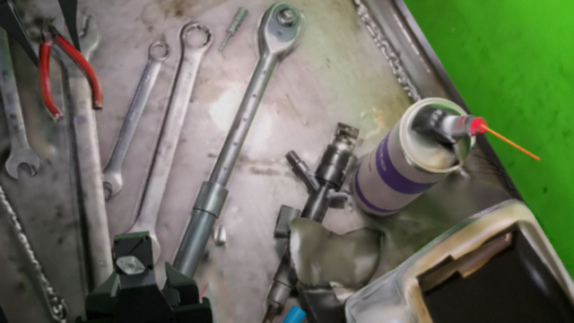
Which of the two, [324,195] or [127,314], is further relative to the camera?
[324,195]

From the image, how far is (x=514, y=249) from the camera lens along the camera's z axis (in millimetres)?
768

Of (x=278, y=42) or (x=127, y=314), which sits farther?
(x=278, y=42)

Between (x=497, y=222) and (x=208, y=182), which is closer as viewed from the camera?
(x=497, y=222)

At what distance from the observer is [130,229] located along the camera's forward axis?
0.787 metres

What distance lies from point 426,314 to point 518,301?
111 mm

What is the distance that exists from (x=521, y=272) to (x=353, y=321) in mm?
175

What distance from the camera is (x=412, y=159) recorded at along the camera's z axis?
0.641 meters

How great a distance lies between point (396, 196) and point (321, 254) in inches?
4.21

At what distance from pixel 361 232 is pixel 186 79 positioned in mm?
252

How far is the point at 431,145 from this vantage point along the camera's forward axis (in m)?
0.628

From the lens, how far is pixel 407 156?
64.3 centimetres

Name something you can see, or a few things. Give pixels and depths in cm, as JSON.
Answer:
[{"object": "dark grey injector assembly", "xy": [327, 176], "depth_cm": 80.2}, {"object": "grey ratchet wrench", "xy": [282, 29], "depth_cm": 85.3}, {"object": "spray can", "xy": [429, 152], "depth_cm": 63.1}, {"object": "red handled pliers", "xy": [50, 31], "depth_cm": 73.3}, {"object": "grey curved sheet", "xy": [308, 248], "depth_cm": 77.8}, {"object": "silver wrench", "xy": [156, 196], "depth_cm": 79.9}]

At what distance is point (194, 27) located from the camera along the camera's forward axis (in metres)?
0.856

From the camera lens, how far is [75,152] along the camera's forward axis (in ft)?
2.609

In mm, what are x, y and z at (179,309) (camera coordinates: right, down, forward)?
(-80, 111, 575)

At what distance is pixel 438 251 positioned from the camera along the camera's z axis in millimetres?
722

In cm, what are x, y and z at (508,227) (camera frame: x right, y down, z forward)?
(21.2, 6.3, 73.7)
